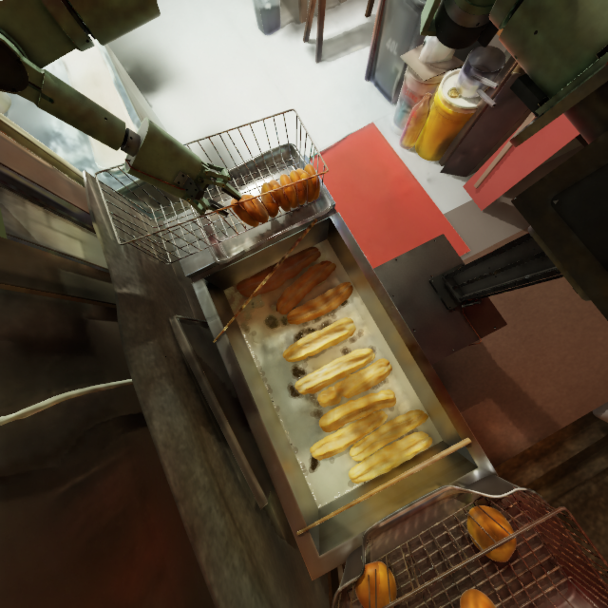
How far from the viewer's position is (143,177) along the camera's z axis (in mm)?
380

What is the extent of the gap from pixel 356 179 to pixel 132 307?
1651mm

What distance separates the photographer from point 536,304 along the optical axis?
1326mm

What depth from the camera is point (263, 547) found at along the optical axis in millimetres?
455

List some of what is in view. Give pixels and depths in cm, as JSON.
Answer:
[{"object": "dough strip", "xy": [371, 468], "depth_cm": 64.0}, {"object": "yellow oil bottle", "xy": [406, 142], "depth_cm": 153.0}, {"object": "brown wire basket", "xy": [551, 514], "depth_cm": 36.1}]

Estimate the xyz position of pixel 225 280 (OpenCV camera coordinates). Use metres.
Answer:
(-0.276, -0.082, 0.721)

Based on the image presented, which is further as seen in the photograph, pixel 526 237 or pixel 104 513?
pixel 526 237

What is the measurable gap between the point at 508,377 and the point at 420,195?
1.333 m

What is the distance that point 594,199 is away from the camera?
0.926ft

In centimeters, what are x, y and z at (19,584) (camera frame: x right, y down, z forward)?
(-35.9, 35.4, 25.9)

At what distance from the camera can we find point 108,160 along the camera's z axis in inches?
27.86

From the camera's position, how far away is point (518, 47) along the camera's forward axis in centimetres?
28.4

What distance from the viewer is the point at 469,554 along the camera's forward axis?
0.469 metres

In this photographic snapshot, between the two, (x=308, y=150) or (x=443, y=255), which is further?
(x=308, y=150)

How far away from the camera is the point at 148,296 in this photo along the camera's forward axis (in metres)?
0.511

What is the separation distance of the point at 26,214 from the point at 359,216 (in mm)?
1522

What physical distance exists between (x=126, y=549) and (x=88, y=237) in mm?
710

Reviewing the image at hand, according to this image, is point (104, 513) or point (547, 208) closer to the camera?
point (547, 208)
